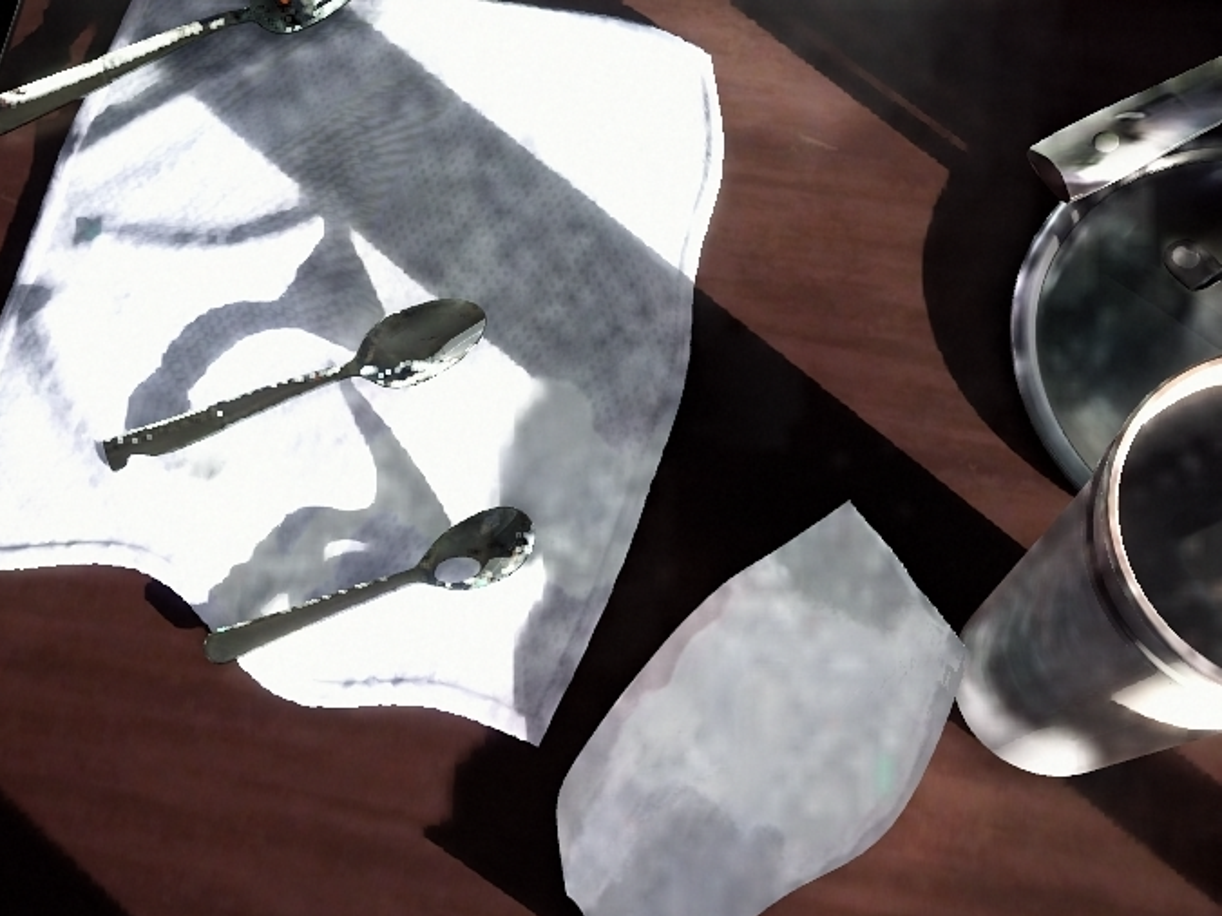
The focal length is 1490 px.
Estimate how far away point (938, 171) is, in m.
0.627
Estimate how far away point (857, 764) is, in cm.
53.2
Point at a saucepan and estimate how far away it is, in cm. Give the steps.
Position in the image: (1058, 163)
Edges: (1121, 101), (1151, 161)
Span in the image = sqrt((1151 - 1121)^2 + (161 - 101)^2) = 67 px
Actual span ≈ 2.5 cm
Depth = focal length * actual span / span in the image = 1490 * 2.5 / 67 = 55.6 cm
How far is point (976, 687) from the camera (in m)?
0.525
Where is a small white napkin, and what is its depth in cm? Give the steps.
Position in the image: (726, 725)
Edges: (566, 891), (935, 609)
Span in the image = sqrt((935 - 566)^2 + (891 - 609)^2) = 464 px
Actual span ≈ 16.9 cm
Depth = focal length * actual span / span in the image = 1490 * 16.9 / 464 = 54.3 cm
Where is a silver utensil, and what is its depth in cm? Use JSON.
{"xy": [38, 95], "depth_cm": 64.2}
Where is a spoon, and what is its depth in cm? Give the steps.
Position in the image: (448, 323)
Edges: (164, 454), (484, 314)
Span in the image = sqrt((484 - 164)^2 + (454 - 314)^2) = 349 px
Actual span ≈ 13.9 cm
Depth = focal length * actual span / span in the image = 1490 * 13.9 / 349 = 59.3 cm
